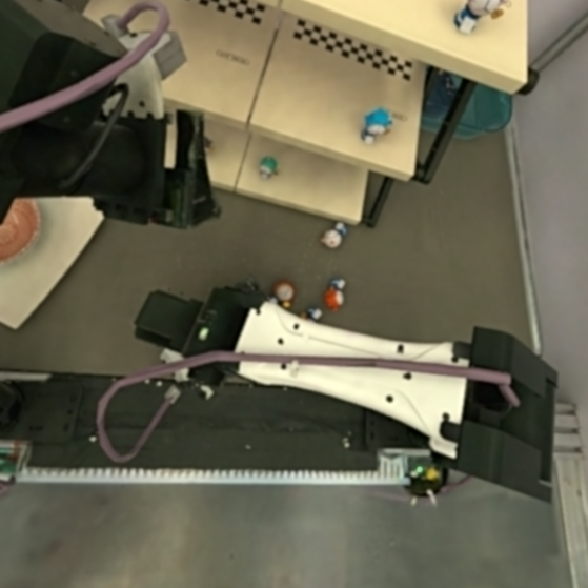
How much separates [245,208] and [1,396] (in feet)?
1.350

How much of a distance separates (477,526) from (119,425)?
0.564 m

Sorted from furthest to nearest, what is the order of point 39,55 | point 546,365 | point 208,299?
point 208,299 > point 546,365 > point 39,55

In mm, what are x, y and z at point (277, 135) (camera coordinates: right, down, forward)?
(-19, -212, 490)

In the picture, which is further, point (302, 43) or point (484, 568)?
point (484, 568)

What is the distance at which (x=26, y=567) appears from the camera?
57.5cm

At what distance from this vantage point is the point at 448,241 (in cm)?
77.2

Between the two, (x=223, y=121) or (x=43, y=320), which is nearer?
(x=223, y=121)

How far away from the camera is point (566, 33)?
2.412 feet

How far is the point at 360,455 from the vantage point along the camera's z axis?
0.668m

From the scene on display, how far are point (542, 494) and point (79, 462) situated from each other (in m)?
0.544

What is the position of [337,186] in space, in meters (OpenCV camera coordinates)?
(0.083, -0.208, 0.708)

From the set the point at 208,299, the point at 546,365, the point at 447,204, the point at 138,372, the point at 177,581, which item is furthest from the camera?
the point at 447,204

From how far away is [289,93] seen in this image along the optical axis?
0.495 m

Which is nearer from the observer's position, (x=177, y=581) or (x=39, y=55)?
(x=39, y=55)

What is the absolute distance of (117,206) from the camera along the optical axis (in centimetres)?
34.0

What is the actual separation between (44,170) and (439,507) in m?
0.705

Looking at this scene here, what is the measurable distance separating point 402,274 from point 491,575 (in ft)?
1.552

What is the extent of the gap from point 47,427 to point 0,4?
1.756ft

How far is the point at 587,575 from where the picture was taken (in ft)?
2.358

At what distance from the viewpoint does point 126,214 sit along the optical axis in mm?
342

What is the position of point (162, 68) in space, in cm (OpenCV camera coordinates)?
(-10.2, -18.0, 29.2)

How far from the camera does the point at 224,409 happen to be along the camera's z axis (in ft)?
2.118
